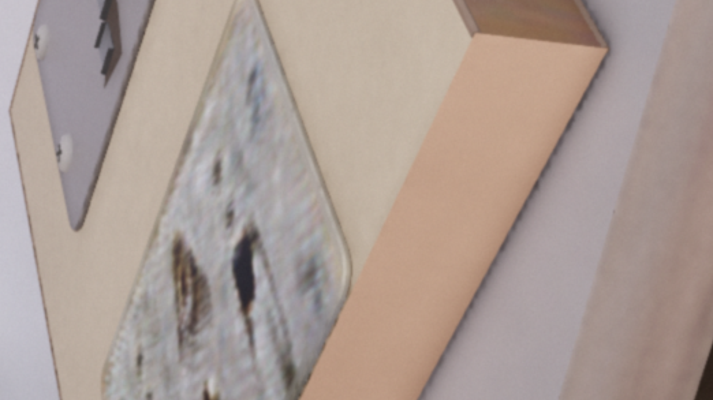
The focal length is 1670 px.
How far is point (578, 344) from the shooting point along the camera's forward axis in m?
0.17

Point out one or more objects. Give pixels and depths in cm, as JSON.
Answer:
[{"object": "wooden board", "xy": [321, 179], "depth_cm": 19.0}]

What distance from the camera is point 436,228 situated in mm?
178

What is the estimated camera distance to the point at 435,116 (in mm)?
167

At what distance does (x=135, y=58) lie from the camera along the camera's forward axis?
0.26 m

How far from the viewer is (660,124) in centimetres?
16.2

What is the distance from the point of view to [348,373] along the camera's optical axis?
0.19 m

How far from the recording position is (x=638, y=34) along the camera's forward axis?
0.16m

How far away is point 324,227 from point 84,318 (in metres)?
0.10

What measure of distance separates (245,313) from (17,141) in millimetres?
141

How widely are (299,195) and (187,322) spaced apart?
1.60 inches

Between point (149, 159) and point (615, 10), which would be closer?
point (615, 10)

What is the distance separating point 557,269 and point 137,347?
9.3 centimetres

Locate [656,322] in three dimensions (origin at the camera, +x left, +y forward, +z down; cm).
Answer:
(-3.0, 17.2, 1.2)

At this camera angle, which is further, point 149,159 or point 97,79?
point 97,79

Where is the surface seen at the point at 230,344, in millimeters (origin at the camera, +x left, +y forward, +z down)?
(16, 212, 18)

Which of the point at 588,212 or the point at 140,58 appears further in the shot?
the point at 140,58

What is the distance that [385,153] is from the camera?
177 mm
